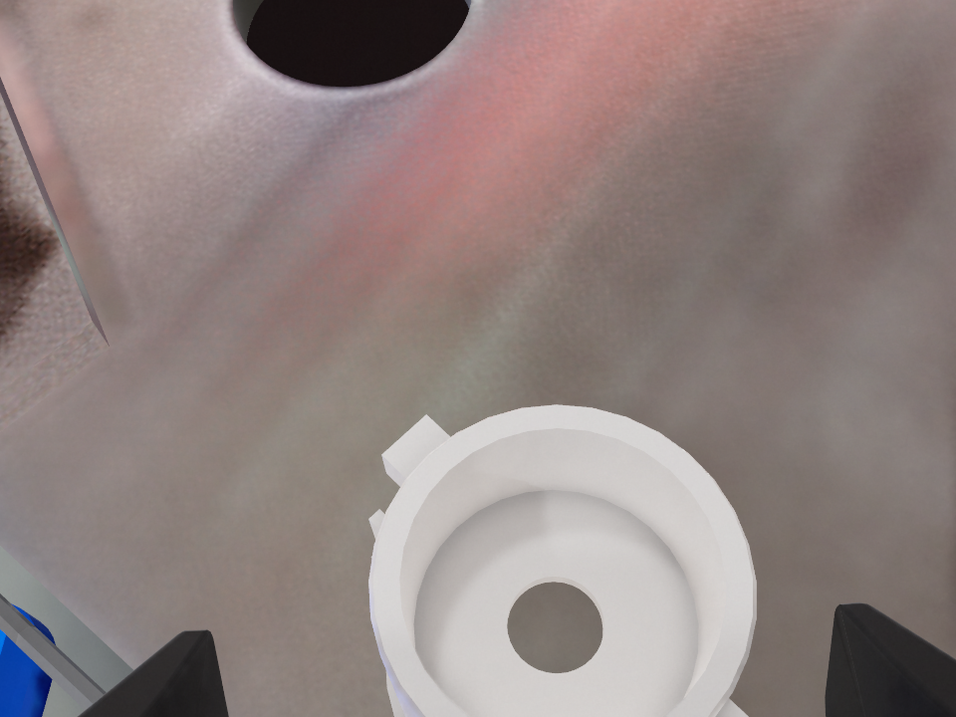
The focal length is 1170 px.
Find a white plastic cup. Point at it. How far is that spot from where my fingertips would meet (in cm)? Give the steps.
Where the fingertips would meet: at (523, 665), depth ≈ 11.8 cm
White plastic cup: at (453, 598), depth ≈ 12.2 cm
Ahead = object depth - fingertip depth = 12.2 - 11.8 = 0.4 cm
Right of the fingertips ≈ -0.7 cm
Down from the fingertips ≈ -0.6 cm
Total distance = √(ahead² + right² + down²) = √(0.4² + (-0.7)² + (-0.6)²) = 1.0 cm
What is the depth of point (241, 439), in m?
0.16
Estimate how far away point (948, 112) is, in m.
0.18
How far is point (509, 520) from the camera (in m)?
0.13
